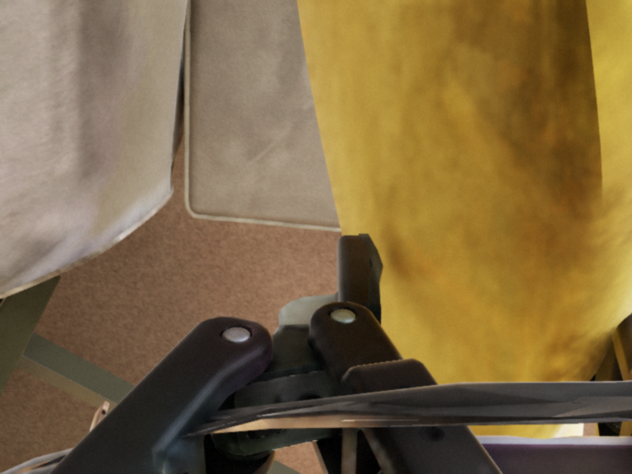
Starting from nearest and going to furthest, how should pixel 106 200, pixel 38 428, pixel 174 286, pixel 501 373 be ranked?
pixel 501 373, pixel 106 200, pixel 174 286, pixel 38 428

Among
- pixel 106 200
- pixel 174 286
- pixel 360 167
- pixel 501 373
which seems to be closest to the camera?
pixel 501 373

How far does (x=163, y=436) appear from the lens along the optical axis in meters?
0.097

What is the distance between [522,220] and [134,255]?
1274 millimetres

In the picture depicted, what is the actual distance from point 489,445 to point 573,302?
2.9 cm

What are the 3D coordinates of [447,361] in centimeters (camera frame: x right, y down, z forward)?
(2.9, 2.8, 16.3)

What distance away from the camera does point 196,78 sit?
731mm

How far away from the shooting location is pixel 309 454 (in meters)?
1.581

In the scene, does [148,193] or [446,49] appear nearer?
[446,49]

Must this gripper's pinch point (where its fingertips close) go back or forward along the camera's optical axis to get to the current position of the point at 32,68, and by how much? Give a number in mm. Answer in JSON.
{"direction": "forward", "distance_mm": 320}

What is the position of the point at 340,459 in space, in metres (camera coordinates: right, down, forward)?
(0.004, 0.038, 0.126)

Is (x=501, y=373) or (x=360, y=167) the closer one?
(x=501, y=373)

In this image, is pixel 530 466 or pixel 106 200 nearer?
pixel 530 466

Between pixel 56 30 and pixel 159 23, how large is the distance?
0.116 meters

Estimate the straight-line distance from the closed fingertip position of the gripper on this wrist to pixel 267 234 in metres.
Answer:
1.164

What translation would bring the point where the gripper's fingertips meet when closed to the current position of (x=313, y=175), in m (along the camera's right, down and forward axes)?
(-0.035, -0.074, 0.613)

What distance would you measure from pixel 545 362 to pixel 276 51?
2.060 ft

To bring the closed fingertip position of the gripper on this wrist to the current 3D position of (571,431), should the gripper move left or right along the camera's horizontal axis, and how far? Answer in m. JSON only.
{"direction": "right", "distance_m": 0.039}

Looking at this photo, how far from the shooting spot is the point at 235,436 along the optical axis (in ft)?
0.401

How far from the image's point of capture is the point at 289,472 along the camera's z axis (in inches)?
49.56

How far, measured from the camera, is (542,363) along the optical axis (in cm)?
13.1

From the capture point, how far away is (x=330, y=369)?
0.114 meters

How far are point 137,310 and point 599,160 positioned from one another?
136.0 centimetres

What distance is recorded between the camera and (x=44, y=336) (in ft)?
4.563

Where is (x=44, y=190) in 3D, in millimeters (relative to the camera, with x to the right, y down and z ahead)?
(-203, -35, 546)

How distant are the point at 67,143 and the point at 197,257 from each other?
2.656 feet

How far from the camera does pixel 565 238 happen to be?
0.332ft
